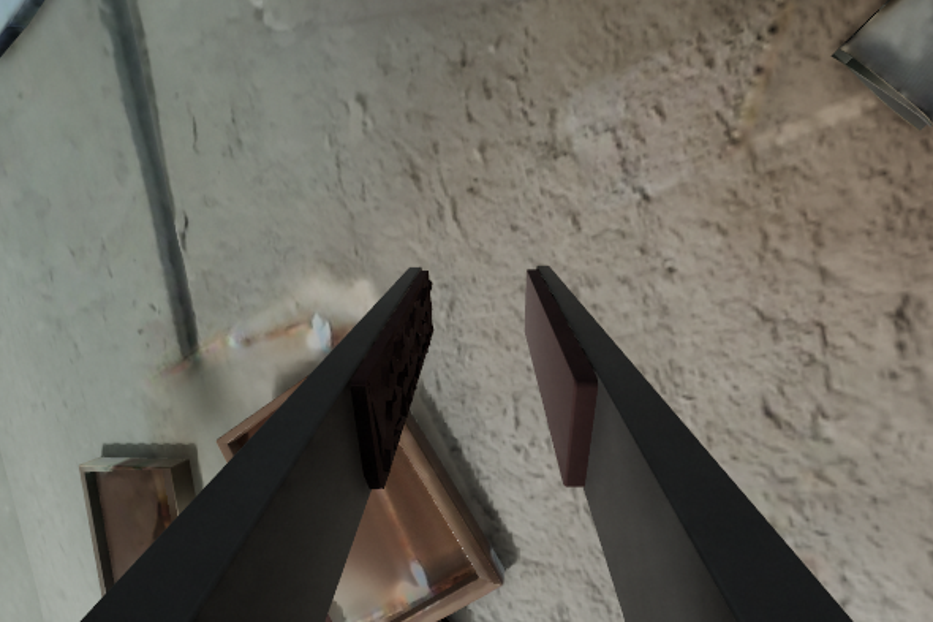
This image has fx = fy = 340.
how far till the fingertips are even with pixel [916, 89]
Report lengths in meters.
About 0.076 meters
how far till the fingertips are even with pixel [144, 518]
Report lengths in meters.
About 0.132 meters
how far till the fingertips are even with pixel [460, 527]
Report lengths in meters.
About 0.058 meters
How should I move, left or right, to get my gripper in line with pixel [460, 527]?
Left
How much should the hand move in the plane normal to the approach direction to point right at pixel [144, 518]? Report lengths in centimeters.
Left 31.7 centimeters, down 26.7 centimeters
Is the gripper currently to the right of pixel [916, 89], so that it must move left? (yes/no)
No
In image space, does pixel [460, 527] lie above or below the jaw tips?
Below
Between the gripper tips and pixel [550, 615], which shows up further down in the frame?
Pixel [550, 615]
